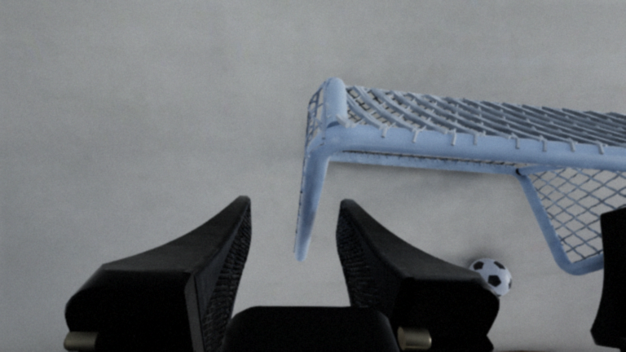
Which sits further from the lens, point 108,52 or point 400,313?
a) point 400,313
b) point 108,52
b) point 108,52
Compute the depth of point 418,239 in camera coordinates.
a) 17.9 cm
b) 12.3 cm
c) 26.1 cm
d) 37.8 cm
c) 26.1 cm
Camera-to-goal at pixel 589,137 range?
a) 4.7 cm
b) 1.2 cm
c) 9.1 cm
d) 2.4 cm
c) 9.1 cm
